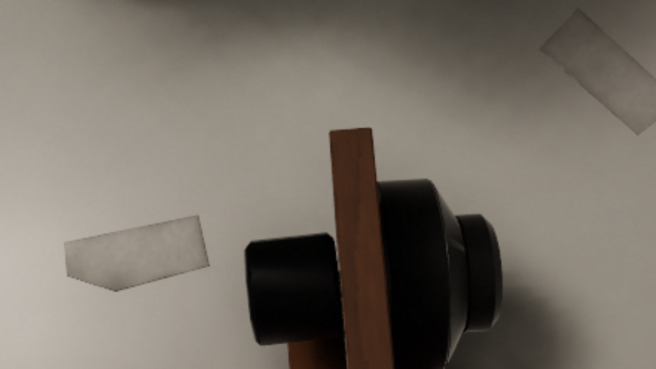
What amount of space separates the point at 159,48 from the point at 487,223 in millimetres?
95

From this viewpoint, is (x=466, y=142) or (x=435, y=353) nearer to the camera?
(x=435, y=353)

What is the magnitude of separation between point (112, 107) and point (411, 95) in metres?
0.07

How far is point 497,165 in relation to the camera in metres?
0.21

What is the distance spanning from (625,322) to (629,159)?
36 mm

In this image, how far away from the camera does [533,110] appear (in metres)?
0.21

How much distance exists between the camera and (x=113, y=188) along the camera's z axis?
0.21 meters

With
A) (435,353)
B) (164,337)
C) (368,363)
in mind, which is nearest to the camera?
(368,363)

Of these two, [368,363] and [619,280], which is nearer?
[368,363]

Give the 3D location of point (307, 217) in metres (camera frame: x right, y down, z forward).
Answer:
(-0.004, 0.007, 0.204)

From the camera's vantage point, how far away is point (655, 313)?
0.644 ft

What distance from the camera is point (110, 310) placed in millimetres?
199

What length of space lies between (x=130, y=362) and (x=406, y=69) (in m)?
0.09

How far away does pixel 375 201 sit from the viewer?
130mm

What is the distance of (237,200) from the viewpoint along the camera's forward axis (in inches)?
8.10

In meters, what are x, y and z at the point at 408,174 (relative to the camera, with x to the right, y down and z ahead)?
(0.017, -0.002, 0.206)

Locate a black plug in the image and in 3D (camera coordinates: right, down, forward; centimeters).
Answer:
[295, 274], at (-0.5, 1.4, 15.1)

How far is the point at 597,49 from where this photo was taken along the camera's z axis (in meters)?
0.21
